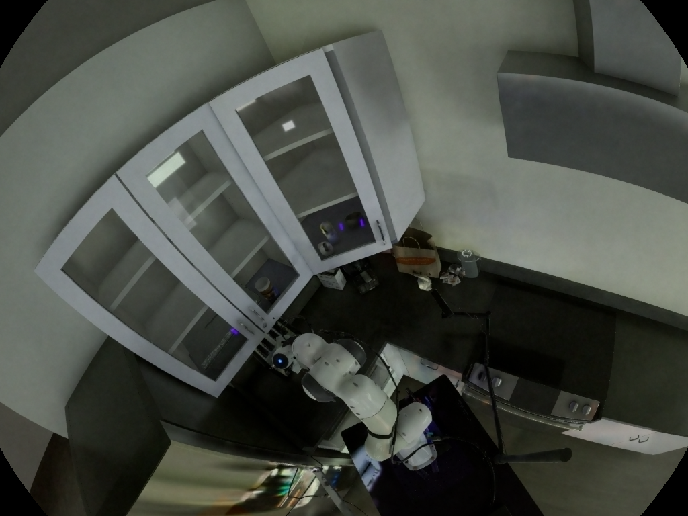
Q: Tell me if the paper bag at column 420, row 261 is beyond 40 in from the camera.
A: Yes.
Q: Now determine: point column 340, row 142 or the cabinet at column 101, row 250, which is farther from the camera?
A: Point column 340, row 142.
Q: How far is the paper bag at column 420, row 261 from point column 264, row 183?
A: Approx. 37.1 in.
